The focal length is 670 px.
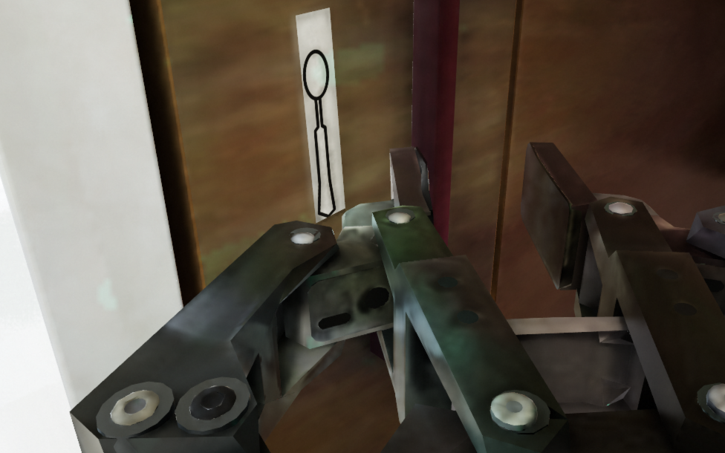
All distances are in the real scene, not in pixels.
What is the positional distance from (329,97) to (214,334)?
0.435 feet

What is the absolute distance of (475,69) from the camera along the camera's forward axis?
26.6cm

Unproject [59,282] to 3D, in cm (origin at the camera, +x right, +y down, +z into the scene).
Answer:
(-7.8, 1.4, 17.3)

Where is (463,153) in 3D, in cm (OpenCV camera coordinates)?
(4.2, -3.1, 28.0)

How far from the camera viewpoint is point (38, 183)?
160 mm

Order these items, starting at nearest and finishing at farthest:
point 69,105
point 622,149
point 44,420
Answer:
point 69,105
point 44,420
point 622,149

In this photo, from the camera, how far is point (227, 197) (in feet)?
0.682

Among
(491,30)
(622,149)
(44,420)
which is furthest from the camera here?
(622,149)

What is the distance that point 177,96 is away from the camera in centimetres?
18.5

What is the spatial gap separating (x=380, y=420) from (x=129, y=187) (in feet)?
0.594

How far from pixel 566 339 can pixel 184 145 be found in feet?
0.410

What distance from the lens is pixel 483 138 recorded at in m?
0.286

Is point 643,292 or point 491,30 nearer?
point 643,292

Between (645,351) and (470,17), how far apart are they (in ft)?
0.615

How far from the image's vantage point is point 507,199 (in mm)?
315

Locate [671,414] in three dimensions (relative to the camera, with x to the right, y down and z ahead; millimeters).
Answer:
(37, 23, 81)

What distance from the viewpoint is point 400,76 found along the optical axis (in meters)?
0.239

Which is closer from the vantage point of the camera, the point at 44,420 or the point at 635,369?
the point at 635,369

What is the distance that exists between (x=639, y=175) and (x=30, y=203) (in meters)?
0.347

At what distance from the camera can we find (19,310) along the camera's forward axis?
0.659 feet

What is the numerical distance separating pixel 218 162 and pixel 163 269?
3.5cm

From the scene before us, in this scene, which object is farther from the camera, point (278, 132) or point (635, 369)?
point (278, 132)

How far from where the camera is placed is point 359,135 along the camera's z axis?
23.6 centimetres
